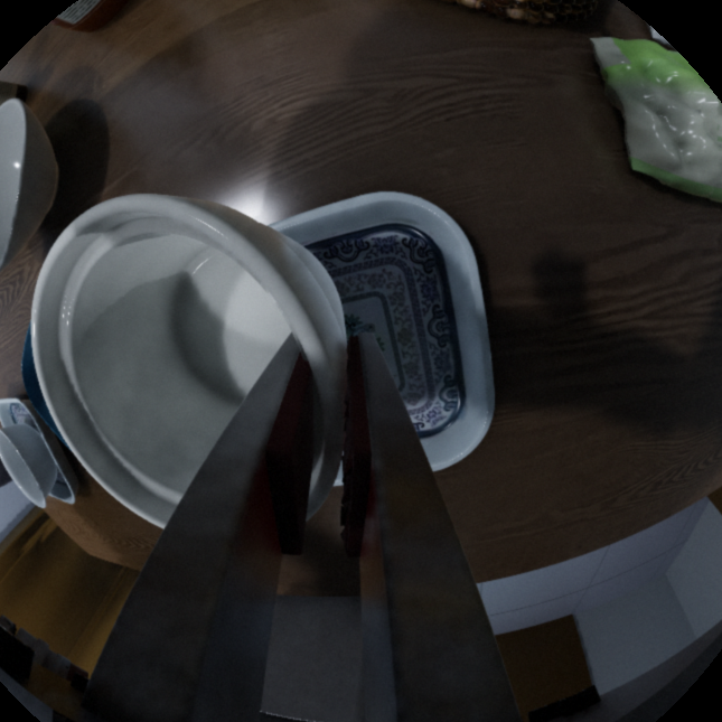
### Looking at this photo, is the small white bowl @ (33, 481) farther from the camera than the green white package @ (634, 158)? Answer yes or no.
Yes

### Looking at this photo, is the spot at pixel (344, 280) farther from the camera than the spot at pixel (240, 368)? Answer yes or no.
Yes

### Looking at this photo, is the spot at pixel (446, 395) farther from the camera than the spot at pixel (274, 312)? Answer yes or no.
Yes

### Looking at this photo, is the spot at pixel (541, 338) farther from the camera than the spot at pixel (345, 660)? Answer yes or no.
No

### How far into the scene is the spot at pixel (593, 123), counting from the camera?
115 mm

